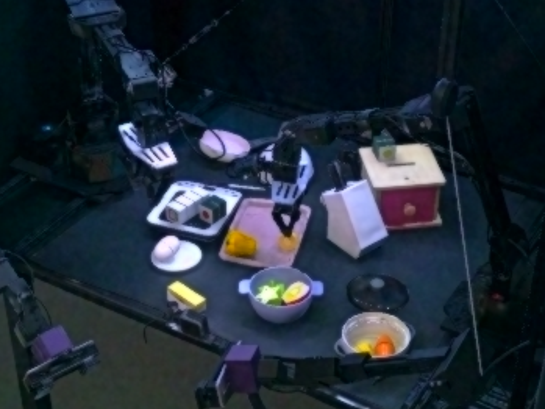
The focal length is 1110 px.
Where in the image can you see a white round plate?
(191, 256)

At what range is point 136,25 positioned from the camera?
263.5 centimetres

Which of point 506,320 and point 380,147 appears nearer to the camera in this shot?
point 506,320

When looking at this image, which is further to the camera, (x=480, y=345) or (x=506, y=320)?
(x=506, y=320)

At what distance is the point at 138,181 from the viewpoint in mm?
2030

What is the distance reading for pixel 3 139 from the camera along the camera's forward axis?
7.799 feet

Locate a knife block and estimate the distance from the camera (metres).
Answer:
(353, 225), 2.164 metres

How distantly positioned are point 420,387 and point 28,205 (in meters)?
0.944

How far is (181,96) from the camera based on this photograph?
8.980 ft

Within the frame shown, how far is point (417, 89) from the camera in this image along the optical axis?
2428 millimetres

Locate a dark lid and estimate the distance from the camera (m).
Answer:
(378, 292), 2.097 m

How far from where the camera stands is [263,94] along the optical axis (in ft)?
8.737

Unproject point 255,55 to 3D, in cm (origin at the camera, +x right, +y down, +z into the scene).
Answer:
(-4.0, -35.1, 261.5)

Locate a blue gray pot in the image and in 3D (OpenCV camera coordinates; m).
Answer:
[278, 275], at (0.012, 0.135, 2.103)

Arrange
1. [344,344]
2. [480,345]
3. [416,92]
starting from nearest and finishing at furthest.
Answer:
1. [480,345]
2. [344,344]
3. [416,92]

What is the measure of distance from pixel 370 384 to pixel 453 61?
766mm

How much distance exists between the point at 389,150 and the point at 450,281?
12.13 inches

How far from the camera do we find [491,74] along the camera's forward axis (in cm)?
231.4

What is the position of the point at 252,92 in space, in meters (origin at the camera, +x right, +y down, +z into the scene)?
(-0.049, -0.269, 2.680)

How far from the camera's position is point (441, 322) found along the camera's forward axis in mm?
2050

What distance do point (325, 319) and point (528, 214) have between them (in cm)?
55.5
